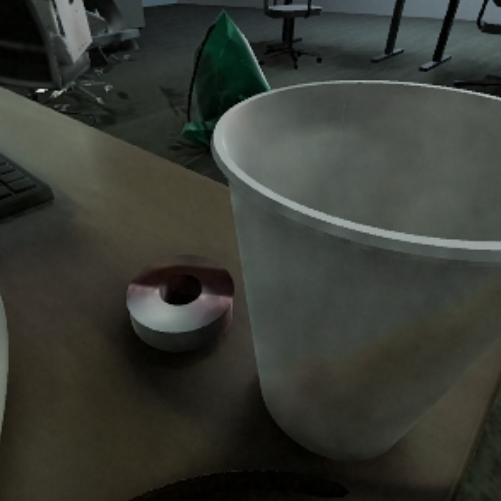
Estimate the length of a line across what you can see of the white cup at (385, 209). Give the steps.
Real size ~ 8.9 cm
Endpoints: (280, 89), (498, 339)
Size in pixels = sqrt((498 - 280)**2 + (339 - 89)**2) = 332 px
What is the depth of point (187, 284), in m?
0.20
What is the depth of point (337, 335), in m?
0.08
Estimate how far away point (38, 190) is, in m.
0.28
